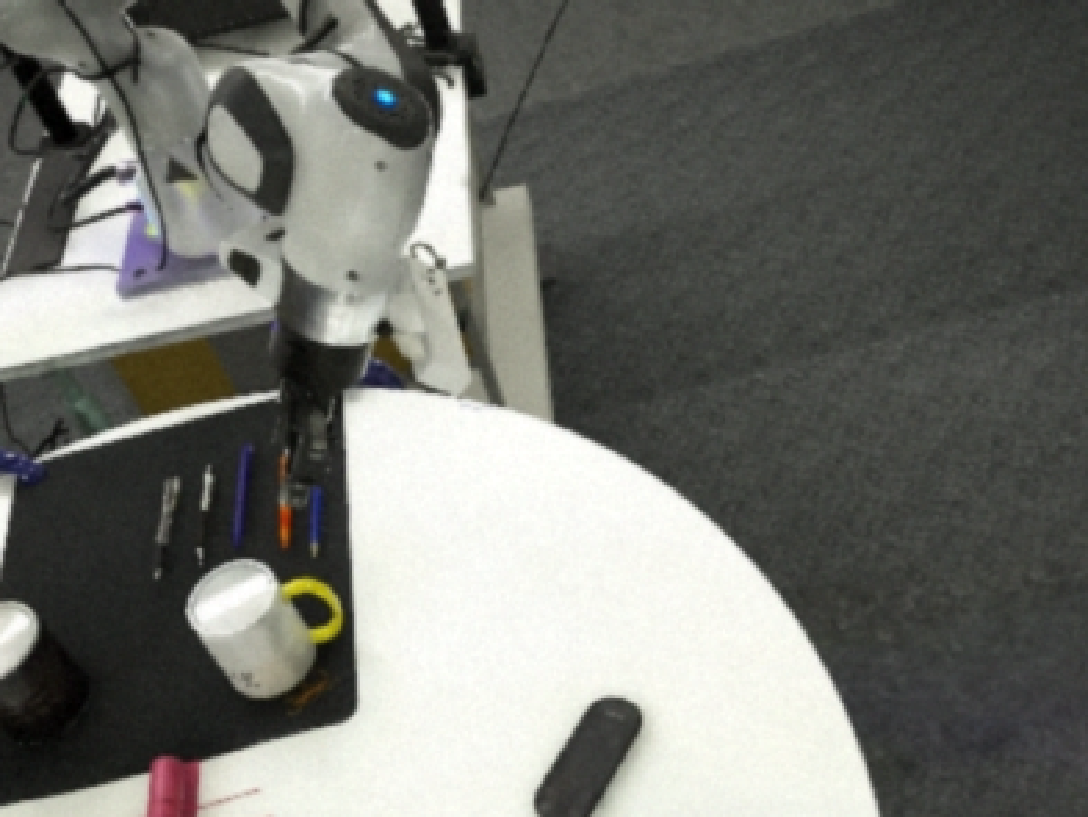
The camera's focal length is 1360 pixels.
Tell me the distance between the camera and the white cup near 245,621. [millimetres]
Around 1132 mm.

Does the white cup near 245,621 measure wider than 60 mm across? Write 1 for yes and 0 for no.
1

